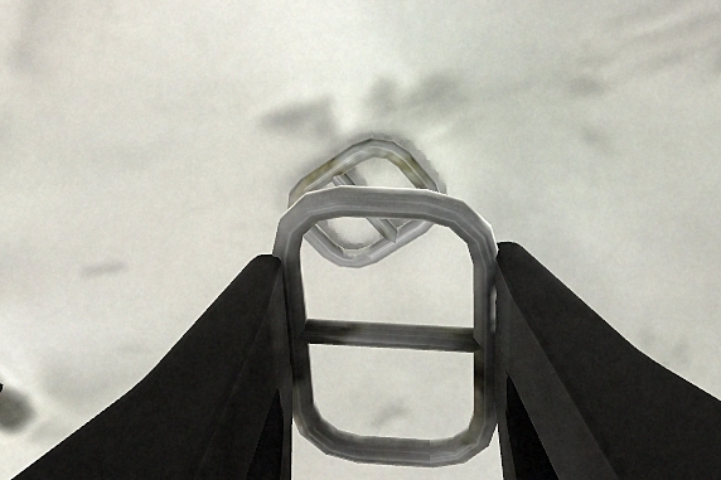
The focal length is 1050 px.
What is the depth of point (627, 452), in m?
0.065
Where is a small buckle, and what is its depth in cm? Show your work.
Position in the image: (402, 456)
Edges: (287, 325), (495, 327)
Apparent size = sqrt((495 - 287)^2 + (327 - 325)^2) = 208 px
Physical size ≈ 2.2 cm
Depth = focal length * physical size / apparent size = 1050 * 2.2 / 208 = 11.1 cm
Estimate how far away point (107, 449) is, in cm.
6.9
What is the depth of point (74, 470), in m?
0.066
